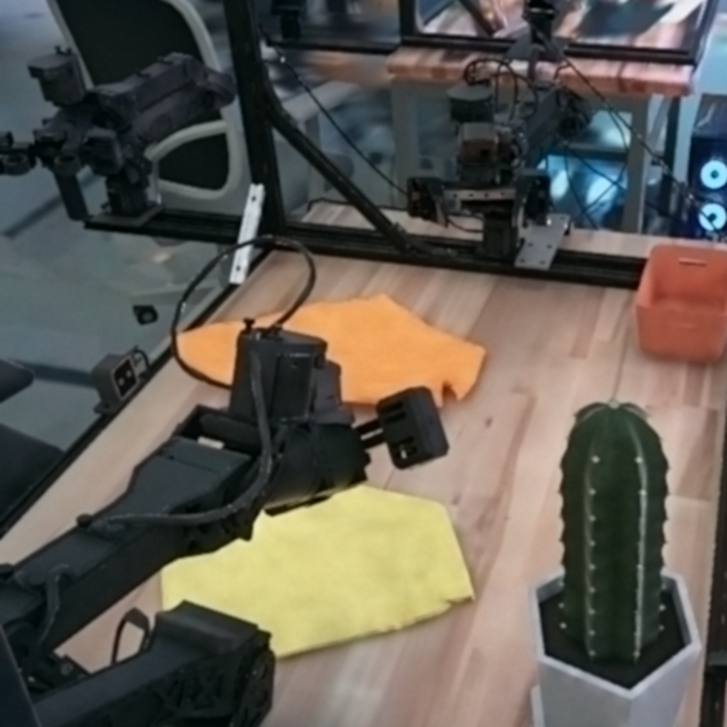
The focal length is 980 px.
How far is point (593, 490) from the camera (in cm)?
61.4
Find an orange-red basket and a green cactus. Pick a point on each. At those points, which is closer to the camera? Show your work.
Orange-red basket: at (704, 310), depth ≈ 139.1 cm
Green cactus: at (619, 726), depth ≈ 70.2 cm
Comparison: 70.2 < 139.1
Answer: green cactus
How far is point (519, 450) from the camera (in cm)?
113.2
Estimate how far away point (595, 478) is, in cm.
61.2
